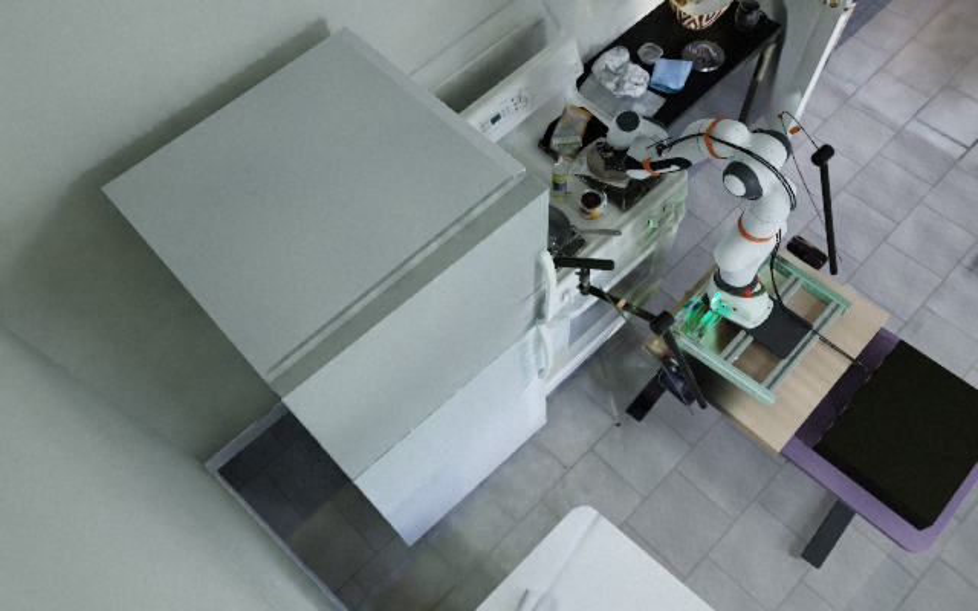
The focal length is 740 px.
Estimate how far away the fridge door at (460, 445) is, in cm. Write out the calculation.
Real size ≈ 74.8 cm
Edge pixels: (380, 513), (550, 369)
Size in the image = √((550 − 380)² + (513 − 369)²) = 223 px
Depth = focal length × real size ÷ size in the image = 740 × 74.8 ÷ 223 = 248.2 cm
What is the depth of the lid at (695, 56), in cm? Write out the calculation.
Real size ≈ 17.4 cm
Edge pixels: (681, 56), (723, 56)
Size in the image = 723 − 681 = 42 px
Depth = focal length × real size ÷ size in the image = 740 × 17.4 ÷ 42 = 306.6 cm
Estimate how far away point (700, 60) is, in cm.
309.7
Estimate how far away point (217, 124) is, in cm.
187.9
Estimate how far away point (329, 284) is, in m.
1.634
